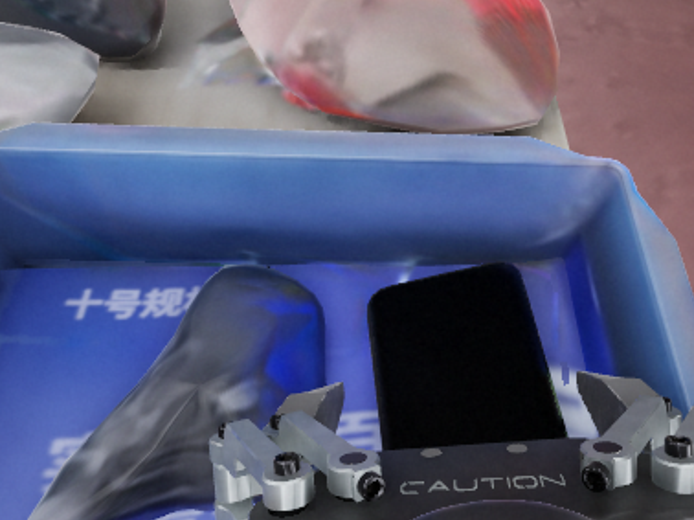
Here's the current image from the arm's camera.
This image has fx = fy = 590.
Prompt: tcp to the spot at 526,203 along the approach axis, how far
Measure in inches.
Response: 1.1 inches

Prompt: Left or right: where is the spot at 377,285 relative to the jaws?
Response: Left

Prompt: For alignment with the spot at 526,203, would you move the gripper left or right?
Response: Right

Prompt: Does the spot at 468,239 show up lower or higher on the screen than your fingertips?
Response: Higher

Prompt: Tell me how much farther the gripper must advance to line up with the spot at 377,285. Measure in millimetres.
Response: 56 millimetres

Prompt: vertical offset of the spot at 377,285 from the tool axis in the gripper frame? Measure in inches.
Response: Up: 1.1 inches

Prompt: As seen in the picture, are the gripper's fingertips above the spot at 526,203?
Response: No

